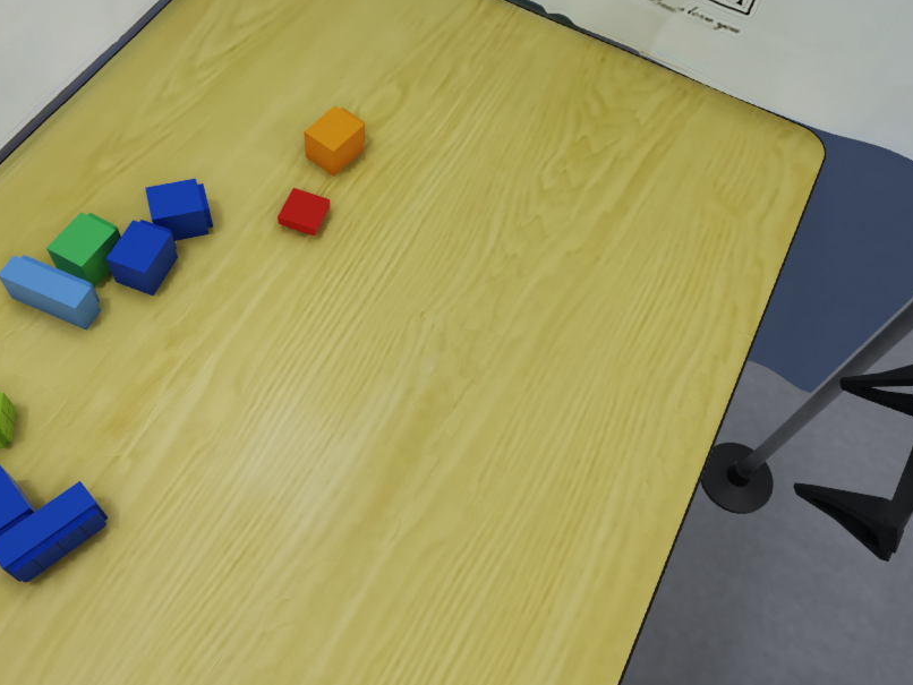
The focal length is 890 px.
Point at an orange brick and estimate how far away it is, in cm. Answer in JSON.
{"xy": [341, 143], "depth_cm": 71.7}
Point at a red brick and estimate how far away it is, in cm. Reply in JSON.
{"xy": [310, 216], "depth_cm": 70.0}
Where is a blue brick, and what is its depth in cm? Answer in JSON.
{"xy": [2, 499], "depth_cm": 55.3}
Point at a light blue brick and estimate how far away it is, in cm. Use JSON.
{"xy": [48, 296], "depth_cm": 62.6}
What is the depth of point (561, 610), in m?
0.58
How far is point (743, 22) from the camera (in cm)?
74.4
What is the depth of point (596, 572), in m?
0.60
